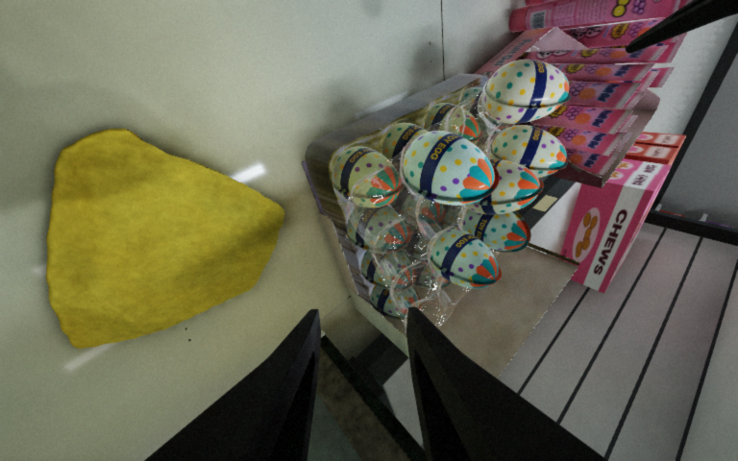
Q: Looking at the wrist camera feed, what's the up/down separation between the tube at (x=578, y=71) and the gripper's pointing line? Roughly is fine. Don't use digits.
A: Ten centimetres up.
Q: I need to center on the tube at (x=578, y=71). Shift left or right?
A: Right.
Q: Camera distance of the tube at (x=578, y=71)? Roughly is fine. Don't use digits.
A: Twenty-eight centimetres.
Q: Tell the distance of the fingers tips to the yellow cloth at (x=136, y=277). Roughly is fine. Don't use digits.
A: Sixteen centimetres.
Q: Is the arm lined up on the toy egg at (x=459, y=254), give or take 4 centimetres?
A: No.
Q: Horizontal and vertical move so the jaws point at the surface at (x=664, y=12)? Roughly is fine. Don't use digits.
A: Thirty centimetres right; fifteen centimetres up.
Q: right of the claw: the surface at (x=17, y=298)?
A: No.
Q: What tool-frame translation puts the tip on the surface at (x=184, y=342)? Roughly is fine. Don't use digits.
A: Fifteen centimetres left; eleven centimetres down; nine centimetres forward.
